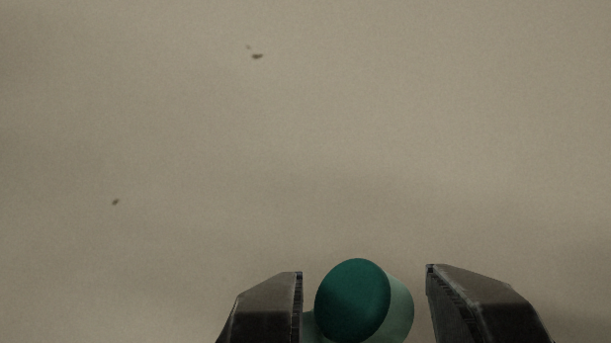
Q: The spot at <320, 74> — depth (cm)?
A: 17.4 centimetres
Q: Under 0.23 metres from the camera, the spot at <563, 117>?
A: yes
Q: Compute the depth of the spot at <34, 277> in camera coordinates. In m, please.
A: 0.157 metres
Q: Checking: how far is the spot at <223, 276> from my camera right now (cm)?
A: 15.3 centimetres
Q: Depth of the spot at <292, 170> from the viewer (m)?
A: 0.163 metres
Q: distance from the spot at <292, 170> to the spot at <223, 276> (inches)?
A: 1.3 inches
